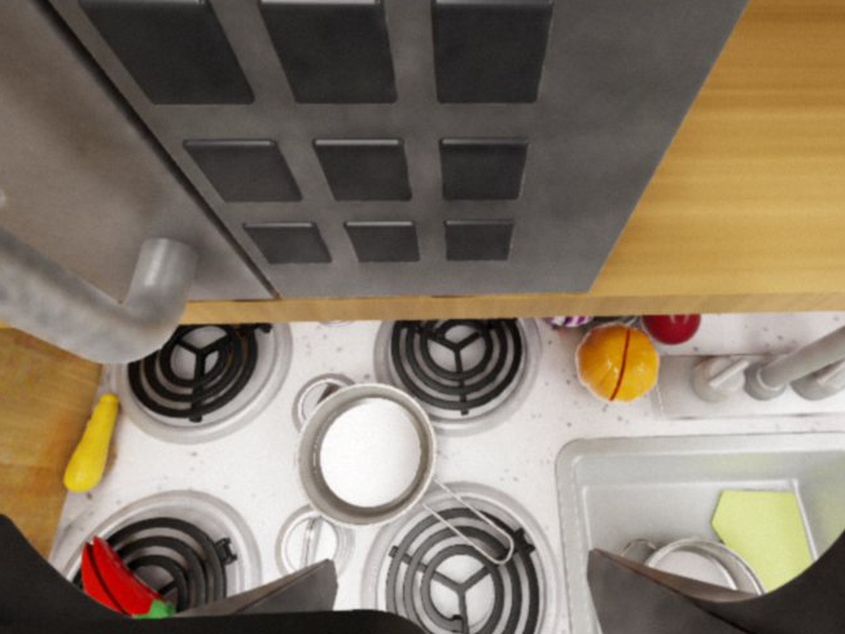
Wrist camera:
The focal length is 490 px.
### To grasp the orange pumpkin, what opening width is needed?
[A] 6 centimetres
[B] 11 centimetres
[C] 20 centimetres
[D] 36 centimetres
[A]

